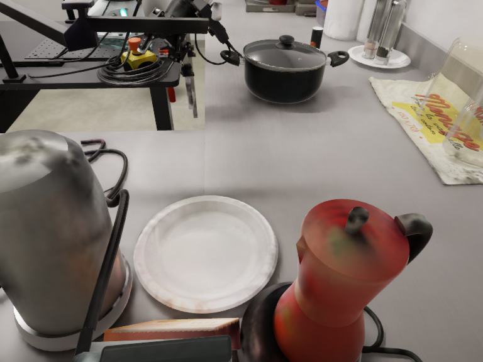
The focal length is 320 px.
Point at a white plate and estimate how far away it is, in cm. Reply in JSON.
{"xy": [185, 242], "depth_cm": 56.2}
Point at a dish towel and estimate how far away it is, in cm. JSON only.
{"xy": [421, 135], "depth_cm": 84.4}
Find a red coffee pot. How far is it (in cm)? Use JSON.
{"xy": [347, 248], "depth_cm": 27.9}
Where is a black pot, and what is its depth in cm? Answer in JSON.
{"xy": [280, 90], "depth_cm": 90.9}
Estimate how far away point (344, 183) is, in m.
0.70
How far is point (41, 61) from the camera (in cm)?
101.4
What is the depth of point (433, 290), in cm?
51.0
